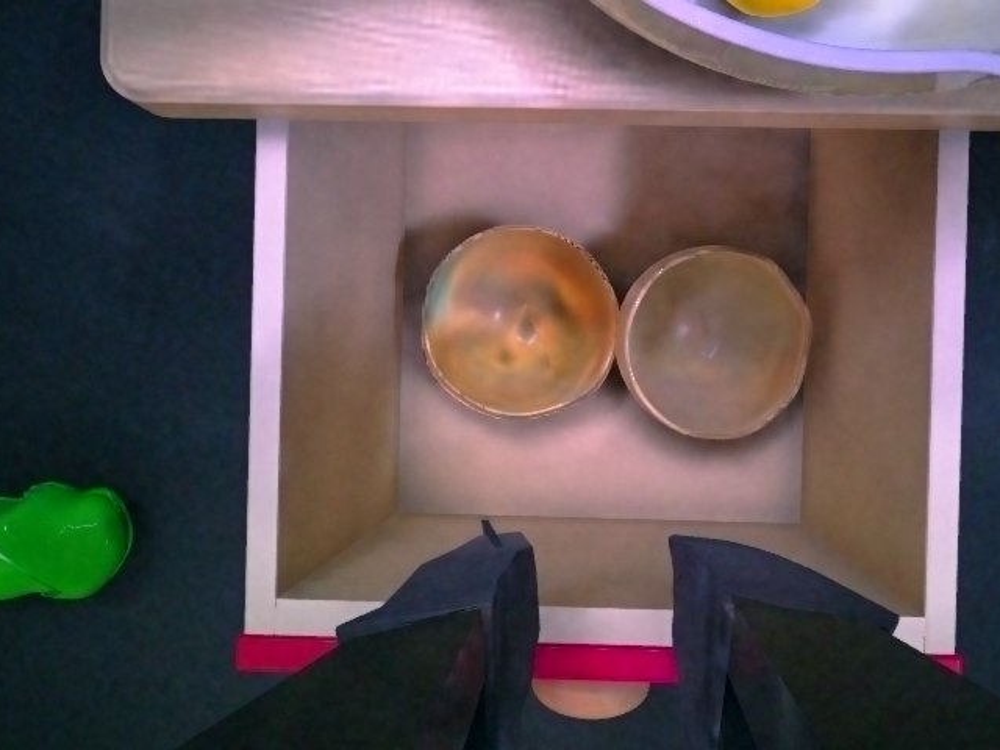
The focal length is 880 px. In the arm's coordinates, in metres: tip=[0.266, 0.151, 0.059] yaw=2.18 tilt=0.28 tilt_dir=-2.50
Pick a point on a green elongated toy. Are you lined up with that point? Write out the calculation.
Green elongated toy: at (44, 547)
Where the gripper would land: (600, 463)
Gap right in the picture ≈ -0.133 m
Gap up in the picture ≈ -0.019 m
Picture right, in the arm's axes = (cos(yaw), sin(yaw)) = (cos(2.18), sin(2.18)) = (-0.572, 0.820)
Picture up, in the arm's axes = (-sin(yaw), cos(yaw)) = (-0.820, -0.572)
Move = gap right × picture right + gap up × picture up = -0.133 × (-0.572, 0.820) + (-0.019) × (-0.820, -0.572) = (0.092, -0.098) m
New position = tip + move = (0.266, 0.151) + (0.092, -0.098) = (0.358, 0.053) m
Distance to move = √(0.092² + (-0.098)²) = 0.134 m
Lined up (within 0.02 m)? 0.134 ≥ 0.02, so no
